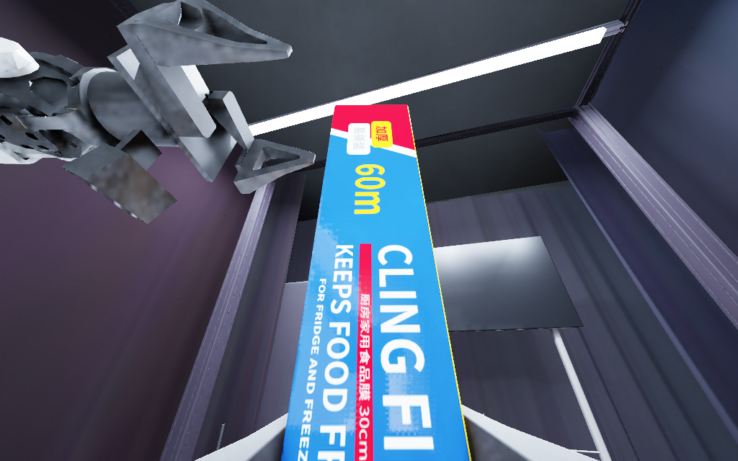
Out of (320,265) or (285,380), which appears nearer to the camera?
(320,265)

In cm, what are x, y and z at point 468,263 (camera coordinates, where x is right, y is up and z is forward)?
(66.9, -22.0, 151.0)

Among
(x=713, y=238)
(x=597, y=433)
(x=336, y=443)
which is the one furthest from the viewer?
(x=597, y=433)

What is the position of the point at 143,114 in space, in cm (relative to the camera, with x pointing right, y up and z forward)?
(-17.3, 8.9, 17.2)

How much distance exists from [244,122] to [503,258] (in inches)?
63.76

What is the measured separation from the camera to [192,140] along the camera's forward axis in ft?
0.64

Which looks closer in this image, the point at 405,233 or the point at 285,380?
the point at 405,233

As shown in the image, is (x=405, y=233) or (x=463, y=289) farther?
(x=463, y=289)

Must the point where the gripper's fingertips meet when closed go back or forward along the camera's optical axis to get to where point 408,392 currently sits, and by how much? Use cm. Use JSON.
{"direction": "back", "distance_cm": 2.1}

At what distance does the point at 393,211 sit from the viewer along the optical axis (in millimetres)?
103

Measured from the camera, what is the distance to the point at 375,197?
0.11 meters

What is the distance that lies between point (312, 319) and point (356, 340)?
0.054 feet

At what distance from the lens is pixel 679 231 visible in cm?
84.3

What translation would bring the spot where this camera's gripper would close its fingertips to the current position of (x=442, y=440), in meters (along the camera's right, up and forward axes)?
(0.018, 0.017, -0.027)

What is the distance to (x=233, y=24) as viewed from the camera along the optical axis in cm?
15.8

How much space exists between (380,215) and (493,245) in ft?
5.45

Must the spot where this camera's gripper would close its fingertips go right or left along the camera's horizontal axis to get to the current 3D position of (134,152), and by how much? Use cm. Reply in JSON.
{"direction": "left", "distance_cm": 17.0}

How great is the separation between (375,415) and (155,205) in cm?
18.9

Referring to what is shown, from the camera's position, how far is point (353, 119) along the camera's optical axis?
0.14m

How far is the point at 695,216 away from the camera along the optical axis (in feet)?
2.77

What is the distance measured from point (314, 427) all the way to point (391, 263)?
0.05 meters

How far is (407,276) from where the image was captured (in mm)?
85

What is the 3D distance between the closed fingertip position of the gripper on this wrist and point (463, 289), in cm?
150.4

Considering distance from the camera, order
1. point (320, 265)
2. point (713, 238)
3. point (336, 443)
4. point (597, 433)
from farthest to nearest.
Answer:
1. point (597, 433)
2. point (713, 238)
3. point (320, 265)
4. point (336, 443)

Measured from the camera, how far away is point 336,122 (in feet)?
0.46

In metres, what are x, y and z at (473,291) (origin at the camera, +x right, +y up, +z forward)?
(0.653, -0.382, 1.413)

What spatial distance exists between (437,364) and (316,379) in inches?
1.46
